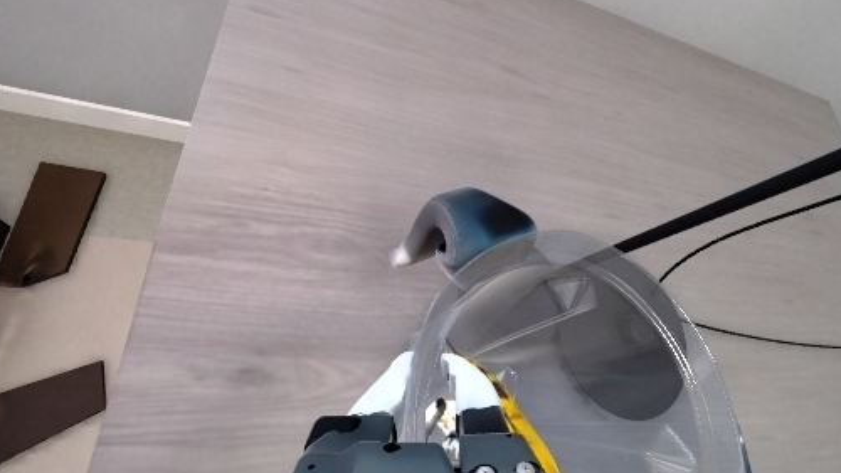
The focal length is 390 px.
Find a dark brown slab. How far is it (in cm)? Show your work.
Location: (31, 413)
Opposite edges: (18, 387), (36, 444)
Apparent size = sqrt((36 - 18)**2 + (444 - 387)**2) = 60 px
True size ~ 11.8 cm
Distance = focal length * true size / apparent size = 390 * 11.8 / 60 = 76.7 cm
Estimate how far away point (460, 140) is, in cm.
46.3
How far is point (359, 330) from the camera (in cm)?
34.7
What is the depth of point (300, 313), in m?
0.335
